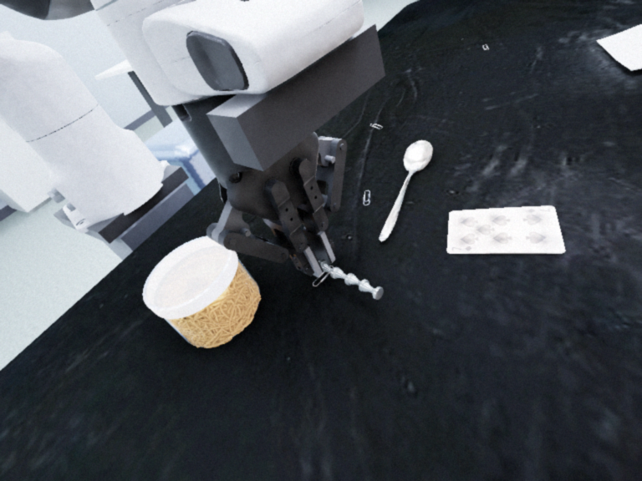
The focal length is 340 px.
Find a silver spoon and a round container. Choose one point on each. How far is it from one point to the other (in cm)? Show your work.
Silver spoon: at (417, 159), depth: about 40.9 cm
Round container: at (221, 316), depth: about 28.8 cm
Offset across the image: about 25.9 cm
Depth offset = 40.9 - 28.8 = 12.1 cm
Straight-line distance = sqrt(offset across the image^2 + depth offset^2) = sqrt(25.9^2 + 12.1^2) = 28.6 cm
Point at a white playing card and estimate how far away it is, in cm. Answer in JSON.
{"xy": [526, 221], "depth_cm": 29.2}
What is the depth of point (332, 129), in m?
0.55
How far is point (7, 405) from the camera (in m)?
0.34
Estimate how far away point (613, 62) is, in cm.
42.9
